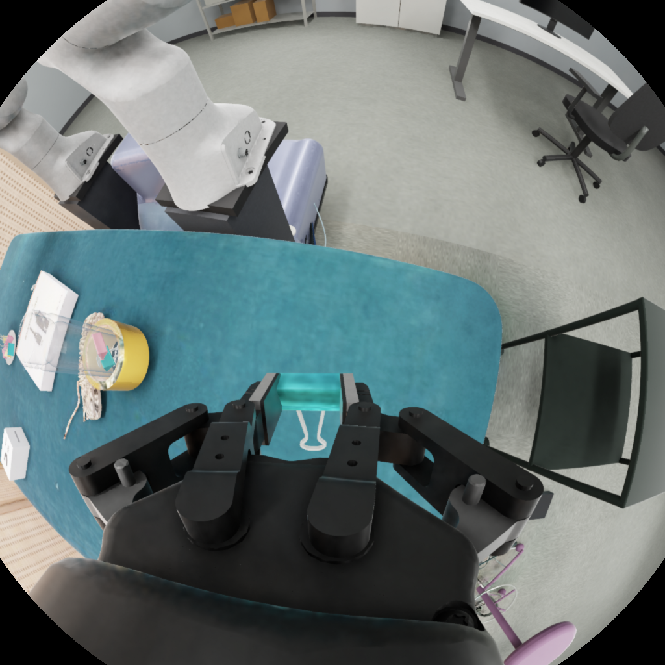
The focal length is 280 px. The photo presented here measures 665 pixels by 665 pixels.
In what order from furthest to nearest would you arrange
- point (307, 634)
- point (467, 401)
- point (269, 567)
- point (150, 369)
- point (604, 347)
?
point (604, 347), point (150, 369), point (467, 401), point (269, 567), point (307, 634)

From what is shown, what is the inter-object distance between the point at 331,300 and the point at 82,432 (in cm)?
49.4

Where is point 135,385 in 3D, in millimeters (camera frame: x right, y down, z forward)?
(-287, 77, 327)

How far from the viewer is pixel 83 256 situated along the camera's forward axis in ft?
1.270

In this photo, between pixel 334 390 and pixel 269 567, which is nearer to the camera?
pixel 269 567

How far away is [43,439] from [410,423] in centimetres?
71.6

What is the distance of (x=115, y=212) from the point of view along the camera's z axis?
1.837 feet

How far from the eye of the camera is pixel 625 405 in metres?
0.579

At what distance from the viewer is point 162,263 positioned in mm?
367

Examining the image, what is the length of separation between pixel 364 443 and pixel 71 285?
24.81 inches

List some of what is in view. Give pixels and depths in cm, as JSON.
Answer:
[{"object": "yellow tape roll", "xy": [128, 344], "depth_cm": 29.9}, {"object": "clear container", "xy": [67, 354], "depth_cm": 20.3}, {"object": "black furniture", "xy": [583, 384], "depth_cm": 61.2}, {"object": "teal binder clip", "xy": [328, 389], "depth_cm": 13.3}, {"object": "stool", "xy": [482, 590], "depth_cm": 70.6}]

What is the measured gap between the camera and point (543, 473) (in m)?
0.518

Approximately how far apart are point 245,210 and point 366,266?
0.761 ft

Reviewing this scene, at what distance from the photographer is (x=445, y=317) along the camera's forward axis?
1.086 feet

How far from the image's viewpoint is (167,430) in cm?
7.8

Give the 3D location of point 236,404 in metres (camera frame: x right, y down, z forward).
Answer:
(-0.036, 0.027, 0.097)

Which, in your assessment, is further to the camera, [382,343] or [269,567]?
[382,343]

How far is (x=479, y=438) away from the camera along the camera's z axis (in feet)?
0.990
